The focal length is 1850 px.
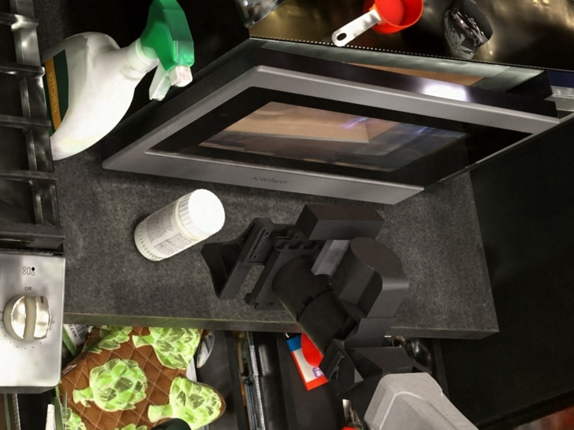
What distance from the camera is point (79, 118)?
6.366ft

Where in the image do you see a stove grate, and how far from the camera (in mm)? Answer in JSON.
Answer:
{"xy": [44, 233], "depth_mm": 1877}

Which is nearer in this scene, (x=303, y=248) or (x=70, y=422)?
(x=303, y=248)

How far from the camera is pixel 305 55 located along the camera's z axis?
193.7 centimetres

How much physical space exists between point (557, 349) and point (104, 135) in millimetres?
695

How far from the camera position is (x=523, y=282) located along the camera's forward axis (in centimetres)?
238.7

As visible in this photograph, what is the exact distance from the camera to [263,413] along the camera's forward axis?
7.415ft

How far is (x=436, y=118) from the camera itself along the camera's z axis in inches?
80.77

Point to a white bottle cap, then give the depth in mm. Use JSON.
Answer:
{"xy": [200, 209], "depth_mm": 2004}

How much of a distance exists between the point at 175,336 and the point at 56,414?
0.649ft

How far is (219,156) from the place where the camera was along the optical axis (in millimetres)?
2069

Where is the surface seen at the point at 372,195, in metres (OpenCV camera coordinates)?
(0.106, -0.025, 2.271)

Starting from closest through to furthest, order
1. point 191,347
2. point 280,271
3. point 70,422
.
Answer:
point 280,271
point 70,422
point 191,347

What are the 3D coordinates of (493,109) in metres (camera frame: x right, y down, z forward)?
(0.230, -0.118, 2.049)

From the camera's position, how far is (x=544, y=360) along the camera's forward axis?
2346 mm

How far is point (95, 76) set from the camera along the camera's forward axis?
1919mm

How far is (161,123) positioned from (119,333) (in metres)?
0.28

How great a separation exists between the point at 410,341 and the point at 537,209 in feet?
0.81

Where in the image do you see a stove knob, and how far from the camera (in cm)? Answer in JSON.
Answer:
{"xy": [25, 323], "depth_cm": 185.3}
